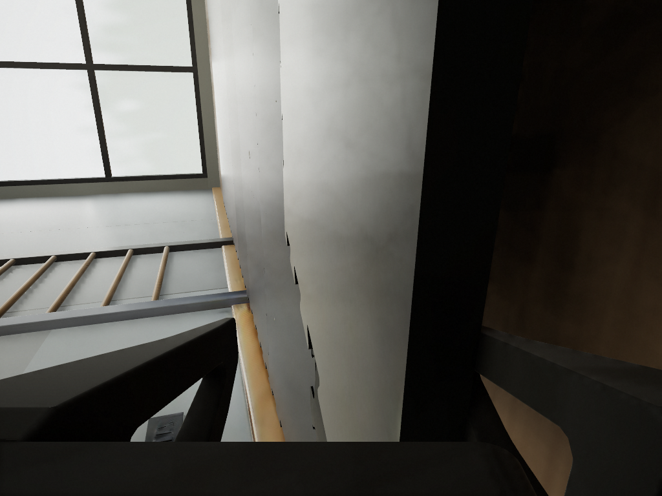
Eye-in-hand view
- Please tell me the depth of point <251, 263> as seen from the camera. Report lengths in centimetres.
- 132.5 cm
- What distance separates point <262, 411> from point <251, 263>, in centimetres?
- 45.6 cm
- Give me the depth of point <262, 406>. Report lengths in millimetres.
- 1095 mm
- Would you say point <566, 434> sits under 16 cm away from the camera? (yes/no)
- Yes
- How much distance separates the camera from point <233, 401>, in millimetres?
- 1133 mm
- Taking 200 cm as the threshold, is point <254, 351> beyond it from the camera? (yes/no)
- No
